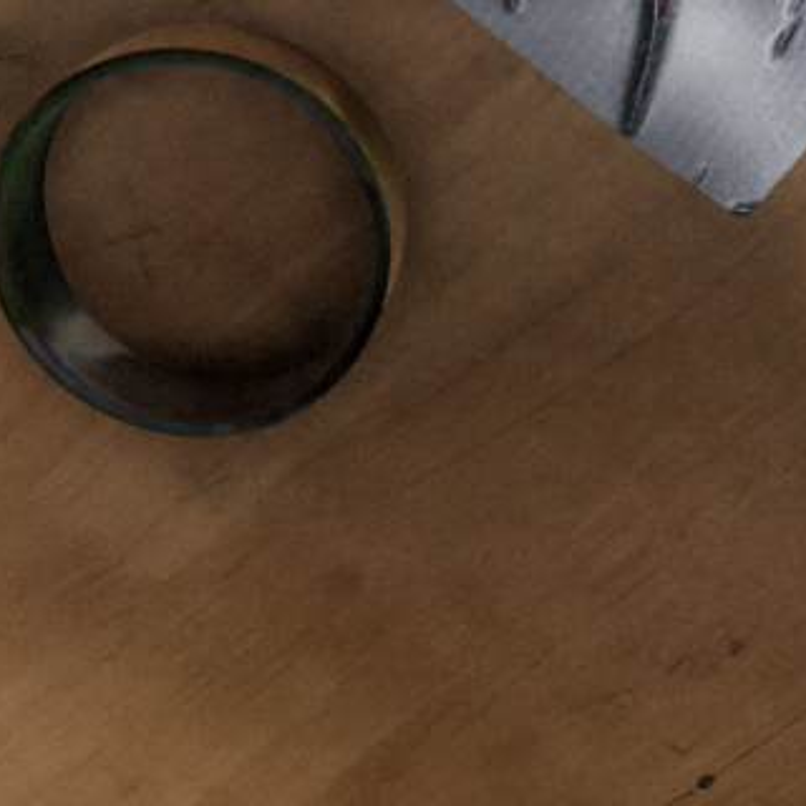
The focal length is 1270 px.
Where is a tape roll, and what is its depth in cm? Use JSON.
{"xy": [59, 318], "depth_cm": 27.2}
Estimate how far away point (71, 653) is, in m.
0.33
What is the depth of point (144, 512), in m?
0.31
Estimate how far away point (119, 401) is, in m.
0.27
